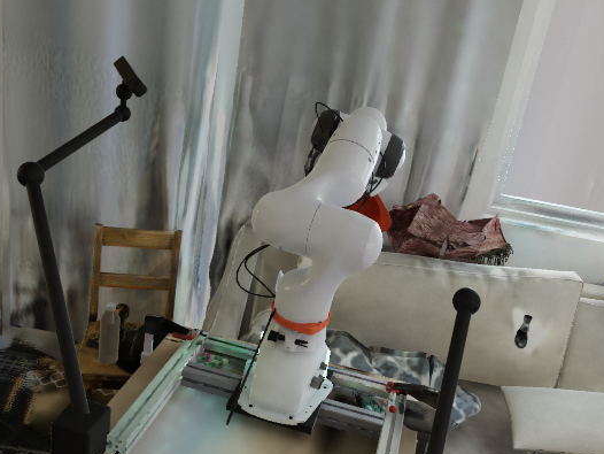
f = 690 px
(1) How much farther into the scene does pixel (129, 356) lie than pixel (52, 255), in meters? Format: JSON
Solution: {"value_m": 0.96}
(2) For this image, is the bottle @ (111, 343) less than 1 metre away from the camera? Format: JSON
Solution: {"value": false}
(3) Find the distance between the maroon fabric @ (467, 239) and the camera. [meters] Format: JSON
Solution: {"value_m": 2.16}
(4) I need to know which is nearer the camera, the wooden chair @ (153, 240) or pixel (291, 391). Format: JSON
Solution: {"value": "pixel (291, 391)"}
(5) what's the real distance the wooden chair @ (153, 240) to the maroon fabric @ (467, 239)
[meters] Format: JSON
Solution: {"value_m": 1.05}
